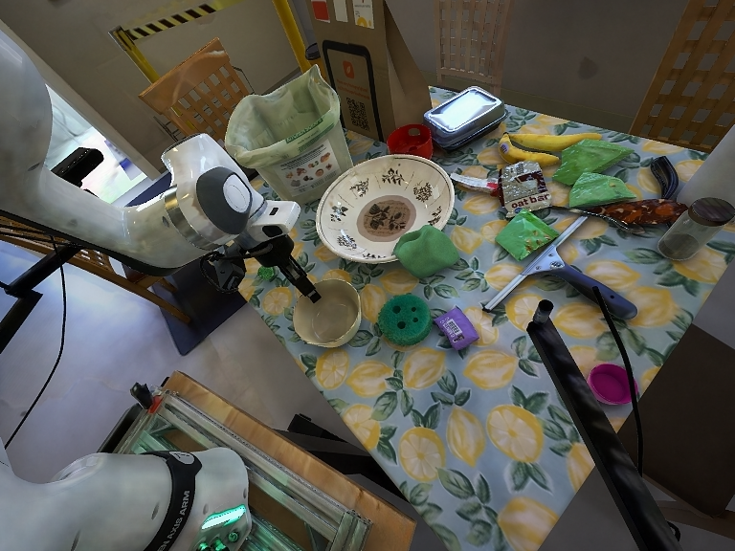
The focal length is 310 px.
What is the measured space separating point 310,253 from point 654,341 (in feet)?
2.296

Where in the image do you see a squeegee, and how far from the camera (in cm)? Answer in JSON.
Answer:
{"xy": [582, 282], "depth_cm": 54.2}

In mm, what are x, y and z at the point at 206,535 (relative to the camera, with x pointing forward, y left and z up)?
(418, 220, -354)

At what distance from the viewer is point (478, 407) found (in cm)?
51.5

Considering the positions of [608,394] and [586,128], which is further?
[586,128]

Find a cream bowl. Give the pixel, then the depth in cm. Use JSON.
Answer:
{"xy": [340, 298], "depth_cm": 68.3}

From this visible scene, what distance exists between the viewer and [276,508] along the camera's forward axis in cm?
51.3

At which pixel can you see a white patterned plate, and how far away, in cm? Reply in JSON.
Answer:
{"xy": [396, 191], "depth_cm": 80.8}

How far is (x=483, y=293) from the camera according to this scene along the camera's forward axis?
2.015 feet

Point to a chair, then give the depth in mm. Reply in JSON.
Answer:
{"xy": [718, 76], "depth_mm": 804}

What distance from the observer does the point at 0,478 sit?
0.245 metres

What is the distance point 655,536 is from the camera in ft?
0.711

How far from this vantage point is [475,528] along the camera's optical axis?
438 millimetres

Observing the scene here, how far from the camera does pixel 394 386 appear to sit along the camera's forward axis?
22.36 inches

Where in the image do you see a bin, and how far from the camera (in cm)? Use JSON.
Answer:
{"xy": [266, 125], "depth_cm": 82.8}

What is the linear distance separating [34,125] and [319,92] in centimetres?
64.3

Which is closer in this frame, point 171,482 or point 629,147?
point 171,482

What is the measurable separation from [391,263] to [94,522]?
58.8 centimetres

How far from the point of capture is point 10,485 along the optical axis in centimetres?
24.6

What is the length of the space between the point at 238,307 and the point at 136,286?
48.1 centimetres

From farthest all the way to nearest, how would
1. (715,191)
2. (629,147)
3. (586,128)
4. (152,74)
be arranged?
(152,74) > (586,128) > (629,147) > (715,191)

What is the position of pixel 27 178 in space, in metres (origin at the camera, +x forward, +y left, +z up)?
(0.256, 0.283, 0.081)

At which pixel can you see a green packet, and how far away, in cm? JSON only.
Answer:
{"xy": [608, 156], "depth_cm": 66.9}
